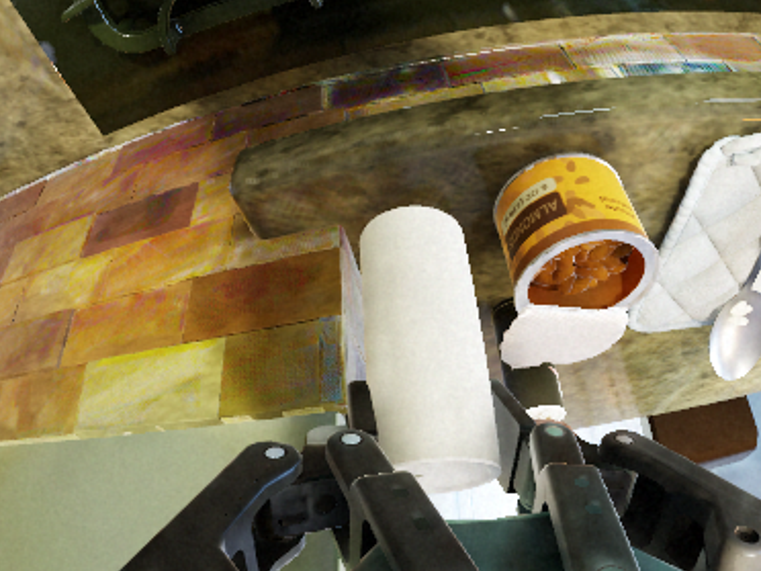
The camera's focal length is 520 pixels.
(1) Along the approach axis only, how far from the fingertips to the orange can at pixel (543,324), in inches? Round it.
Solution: Moving straight along its axis, the tool tip reaches the level of the orange can at pixel (543,324) after 4 in.
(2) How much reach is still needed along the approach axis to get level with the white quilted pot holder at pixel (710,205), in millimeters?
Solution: Looking down the gripper's axis, the fingertips are behind the white quilted pot holder at pixel (710,205) by 116 mm.
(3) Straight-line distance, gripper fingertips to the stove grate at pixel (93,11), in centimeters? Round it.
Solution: The straight-line distance between the gripper tips and the stove grate at pixel (93,11) is 35 cm.
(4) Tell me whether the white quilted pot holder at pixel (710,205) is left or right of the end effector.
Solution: Relative to my fingers, the white quilted pot holder at pixel (710,205) is on my right.
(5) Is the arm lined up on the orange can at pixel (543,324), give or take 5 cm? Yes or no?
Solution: no
